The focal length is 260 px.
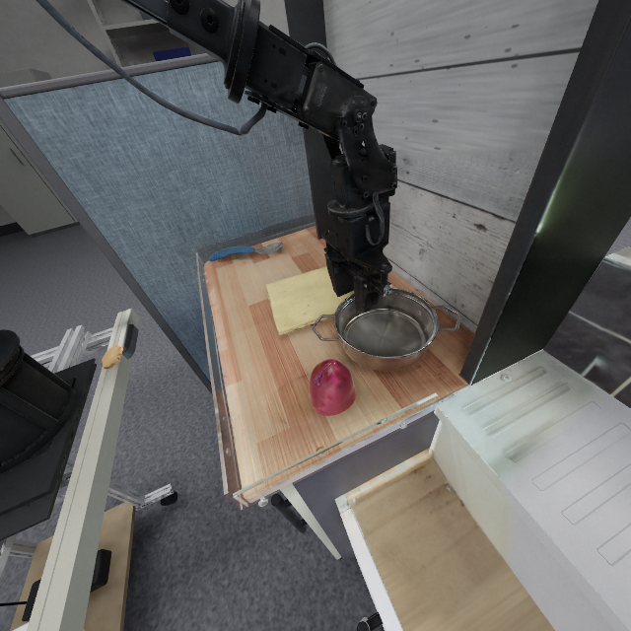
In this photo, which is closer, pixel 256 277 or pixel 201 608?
pixel 256 277

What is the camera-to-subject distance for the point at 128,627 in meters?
0.572

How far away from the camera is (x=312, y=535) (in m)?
0.640

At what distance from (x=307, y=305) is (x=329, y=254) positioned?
0.261 ft

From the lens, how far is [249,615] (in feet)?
1.832

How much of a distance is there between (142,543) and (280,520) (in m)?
0.362

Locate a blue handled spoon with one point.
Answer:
[274,248]

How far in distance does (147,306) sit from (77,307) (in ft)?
5.039

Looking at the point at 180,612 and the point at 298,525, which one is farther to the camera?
the point at 180,612

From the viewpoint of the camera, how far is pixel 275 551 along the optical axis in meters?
0.629

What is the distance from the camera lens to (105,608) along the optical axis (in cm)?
53.4

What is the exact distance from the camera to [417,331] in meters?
0.280

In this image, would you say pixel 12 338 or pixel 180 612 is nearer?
pixel 12 338

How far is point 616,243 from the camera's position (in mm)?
1292

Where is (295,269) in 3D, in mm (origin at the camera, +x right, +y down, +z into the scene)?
(-32, -72, 411)

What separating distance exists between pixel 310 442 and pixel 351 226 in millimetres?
183

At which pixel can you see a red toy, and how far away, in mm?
(323, 397), 214 mm

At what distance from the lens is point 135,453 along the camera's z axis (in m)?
0.861

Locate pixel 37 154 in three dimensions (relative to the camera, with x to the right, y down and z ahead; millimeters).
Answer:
(-374, -217, 355)

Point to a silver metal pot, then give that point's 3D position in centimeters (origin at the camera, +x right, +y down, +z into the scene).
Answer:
(397, 336), at (8.7, 2.2, 27.9)
